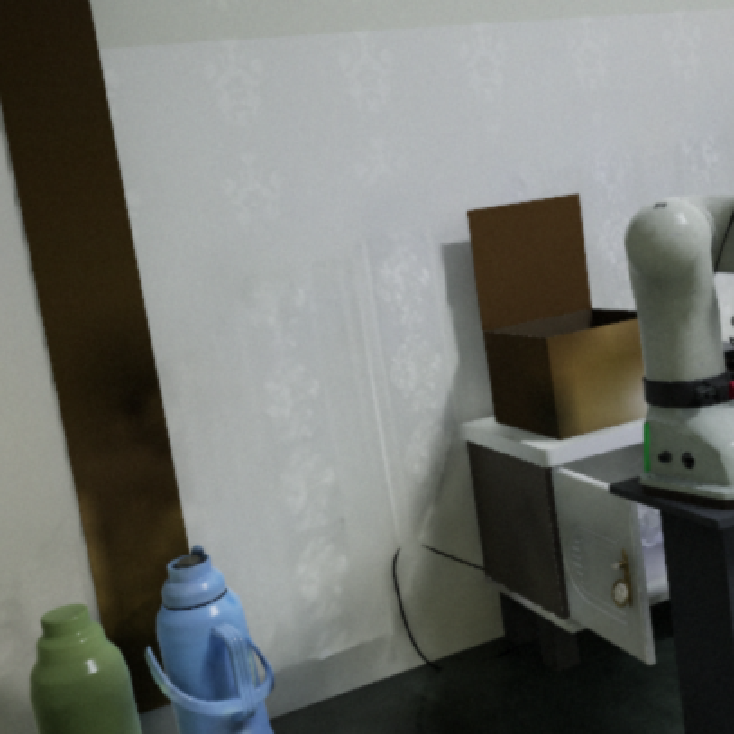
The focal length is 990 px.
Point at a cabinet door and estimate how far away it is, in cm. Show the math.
Pixel: (583, 513)
Edges: (593, 477), (613, 643)
Apparent size = √((613 − 593)² + (643 − 477)²) = 167 px
True size ≈ 28.7 cm
Depth = focal length × true size ÷ apparent size = 990 × 28.7 ÷ 167 = 170.1 cm
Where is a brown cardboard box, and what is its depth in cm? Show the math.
Pixel: (532, 247)
Edges: (481, 329), (614, 310)
Apparent size = √((614 − 481)² + (329 − 310)²) = 134 px
True size ≈ 27.7 cm
Depth = focal length × true size ÷ apparent size = 990 × 27.7 ÷ 134 = 204.6 cm
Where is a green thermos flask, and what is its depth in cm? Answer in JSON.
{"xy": [82, 704], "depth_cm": 152.0}
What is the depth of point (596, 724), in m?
1.711
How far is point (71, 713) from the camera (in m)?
1.518
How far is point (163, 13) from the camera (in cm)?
175.6
